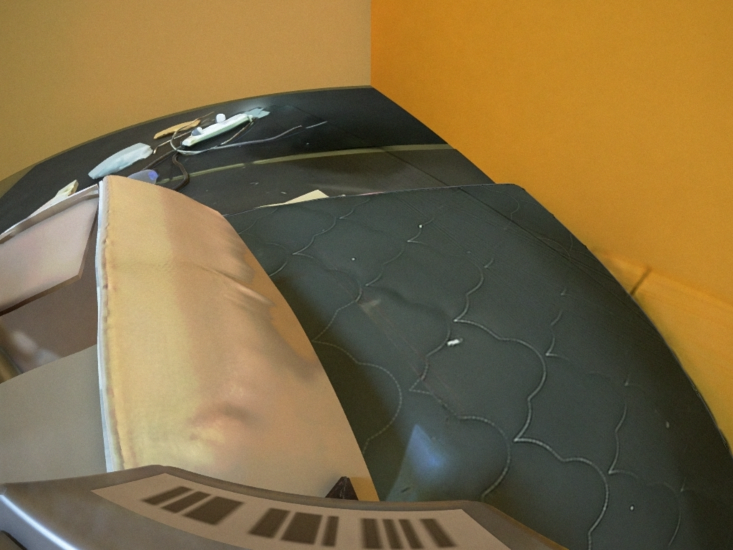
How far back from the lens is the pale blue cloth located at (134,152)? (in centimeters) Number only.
94.3
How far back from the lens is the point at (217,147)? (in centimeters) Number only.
91.5
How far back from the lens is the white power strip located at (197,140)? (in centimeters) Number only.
93.3
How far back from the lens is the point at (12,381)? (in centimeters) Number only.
9.6
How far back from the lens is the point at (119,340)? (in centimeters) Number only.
11.3
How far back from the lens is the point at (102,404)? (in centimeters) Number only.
9.6
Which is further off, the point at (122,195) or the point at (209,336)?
point at (122,195)
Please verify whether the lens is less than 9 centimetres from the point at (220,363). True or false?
False
